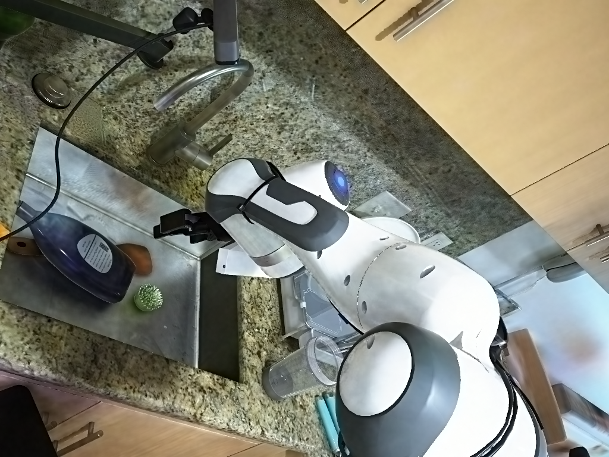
Let me know the depth of the point at 345,173. No need to be exact. -> 5 feet
How far off is the metal tap fixture at 203,165 from the blue bottle at 90,269? No need to be exact. -> 1 foot
What's the distance from my viewpoint to the clear drinking cup at 280,384? No need to be exact. -> 4 feet
How far is it from the point at 345,173 over to the tap spout at 195,81? No need to be exact. -> 2 feet
Taking 6 feet as the threshold, is the green scrubber at 148,303 beyond it from the camera? True or false? -> False
In terms of depth, which comes first from the camera: the point at 555,242 or the tap spout at 195,81? -> The tap spout at 195,81
Estimate how far from the lens the metal tap fixture at 203,165 is. No need to be exact. -> 4 feet
What's nearer the camera in this picture, the point at 254,288 or the blue bottle at 90,269? -> The blue bottle at 90,269
